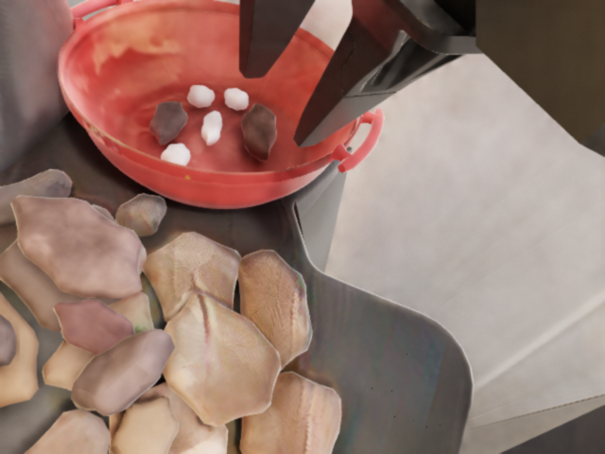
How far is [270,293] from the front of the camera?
0.177 m

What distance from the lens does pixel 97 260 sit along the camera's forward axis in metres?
0.155

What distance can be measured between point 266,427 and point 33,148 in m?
0.172

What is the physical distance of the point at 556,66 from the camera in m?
0.074

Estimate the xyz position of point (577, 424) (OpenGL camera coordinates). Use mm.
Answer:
(156, -112, -255)

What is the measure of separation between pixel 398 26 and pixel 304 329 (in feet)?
0.368

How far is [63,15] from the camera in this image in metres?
0.192

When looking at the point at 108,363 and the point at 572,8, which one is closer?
the point at 572,8

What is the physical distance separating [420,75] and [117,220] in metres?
0.133

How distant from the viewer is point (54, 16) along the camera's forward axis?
18.3 cm

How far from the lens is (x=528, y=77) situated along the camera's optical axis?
78 millimetres

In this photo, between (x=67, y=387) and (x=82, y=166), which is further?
(x=82, y=166)

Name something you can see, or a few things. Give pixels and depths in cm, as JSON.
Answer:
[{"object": "reddish stone", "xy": [104, 328], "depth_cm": 14.5}, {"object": "heaped tan stone", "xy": [238, 367], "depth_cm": 14.4}]

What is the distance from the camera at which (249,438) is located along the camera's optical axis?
0.144 meters

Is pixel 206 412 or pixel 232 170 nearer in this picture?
pixel 206 412

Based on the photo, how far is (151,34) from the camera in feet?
0.820

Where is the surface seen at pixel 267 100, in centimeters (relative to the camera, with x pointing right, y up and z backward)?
(-2.1, 7.8, -27.7)

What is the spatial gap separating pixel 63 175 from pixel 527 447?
1.026ft
